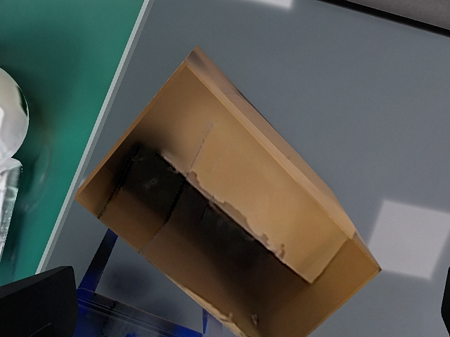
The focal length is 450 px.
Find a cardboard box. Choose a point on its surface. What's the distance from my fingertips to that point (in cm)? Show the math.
Where the fingertips would meet: pixel (260, 288), depth ≈ 10.9 cm
Cardboard box: pixel (245, 259), depth ≈ 93.1 cm
Forward = object depth − fingertip depth = 93.1 − 10.9 = 82.2 cm
Right of the fingertips ≈ 3.4 cm
Down from the fingertips ≈ 16.0 cm
Total distance = √(forward² + right² + down²) = √(82.2² + 3.4² + 16.0²) = 83.8 cm
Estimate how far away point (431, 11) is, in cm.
78.8
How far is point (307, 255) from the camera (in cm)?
93.0
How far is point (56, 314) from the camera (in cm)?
9.6
